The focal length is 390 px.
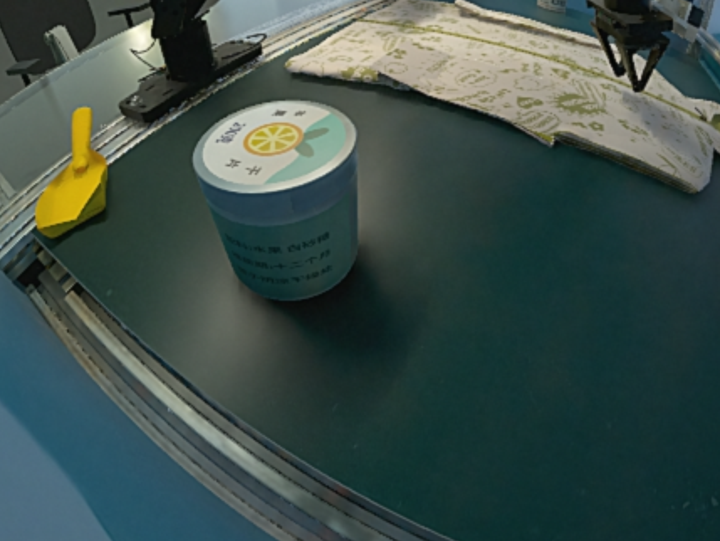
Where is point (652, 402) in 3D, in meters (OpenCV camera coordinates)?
(0.172, 0.080, 0.173)

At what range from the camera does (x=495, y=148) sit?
314 mm

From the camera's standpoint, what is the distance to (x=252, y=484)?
0.644ft

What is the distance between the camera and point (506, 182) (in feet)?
0.94

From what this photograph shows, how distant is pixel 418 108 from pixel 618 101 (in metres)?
0.26

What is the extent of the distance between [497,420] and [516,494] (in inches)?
1.56

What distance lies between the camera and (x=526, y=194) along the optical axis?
0.912ft

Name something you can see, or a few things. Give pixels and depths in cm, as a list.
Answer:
- round container [309,239]: 18.2 cm

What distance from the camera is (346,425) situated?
17.8 centimetres

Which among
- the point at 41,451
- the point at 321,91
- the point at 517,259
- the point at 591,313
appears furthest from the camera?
the point at 321,91

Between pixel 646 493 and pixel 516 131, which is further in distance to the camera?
pixel 516 131

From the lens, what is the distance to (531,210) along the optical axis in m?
0.27

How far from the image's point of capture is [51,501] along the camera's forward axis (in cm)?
5.9

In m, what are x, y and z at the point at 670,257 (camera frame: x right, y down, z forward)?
(0.246, -0.004, 0.237)

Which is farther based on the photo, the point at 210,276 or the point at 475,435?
the point at 210,276

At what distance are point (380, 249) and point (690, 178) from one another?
32.5 centimetres

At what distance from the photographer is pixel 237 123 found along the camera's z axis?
0.19m

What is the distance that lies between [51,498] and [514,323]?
0.730 ft
